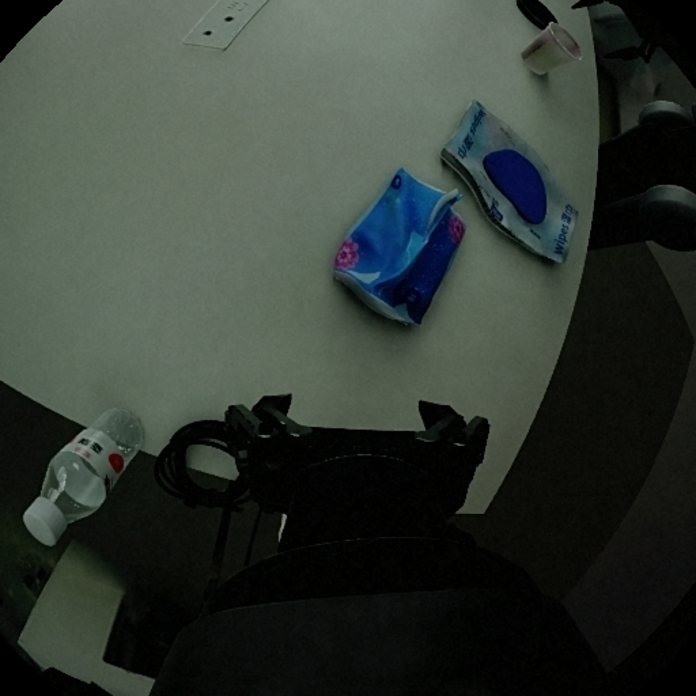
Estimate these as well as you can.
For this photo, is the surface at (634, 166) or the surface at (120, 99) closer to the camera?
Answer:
The surface at (120, 99).
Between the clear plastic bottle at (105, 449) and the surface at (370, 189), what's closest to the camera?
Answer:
The clear plastic bottle at (105, 449).
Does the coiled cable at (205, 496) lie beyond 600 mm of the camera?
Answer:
No.
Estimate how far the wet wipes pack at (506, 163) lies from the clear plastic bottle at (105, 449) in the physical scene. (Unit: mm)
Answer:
519 mm.
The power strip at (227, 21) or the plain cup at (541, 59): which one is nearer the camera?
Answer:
The power strip.
